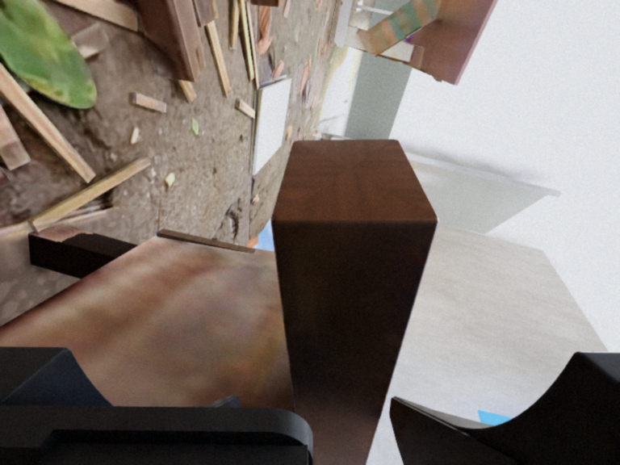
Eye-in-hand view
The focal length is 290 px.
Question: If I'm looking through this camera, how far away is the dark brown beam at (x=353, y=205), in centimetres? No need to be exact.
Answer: approx. 7 cm

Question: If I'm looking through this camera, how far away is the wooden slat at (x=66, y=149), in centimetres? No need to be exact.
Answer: approx. 32 cm

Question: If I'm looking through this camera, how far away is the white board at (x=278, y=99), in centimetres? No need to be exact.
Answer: approx. 104 cm

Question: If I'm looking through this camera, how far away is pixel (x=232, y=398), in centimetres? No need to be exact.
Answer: approx. 13 cm

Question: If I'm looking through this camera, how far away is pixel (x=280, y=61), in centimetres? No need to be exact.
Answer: approx. 106 cm

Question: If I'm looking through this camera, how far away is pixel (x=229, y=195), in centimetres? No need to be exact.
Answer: approx. 88 cm

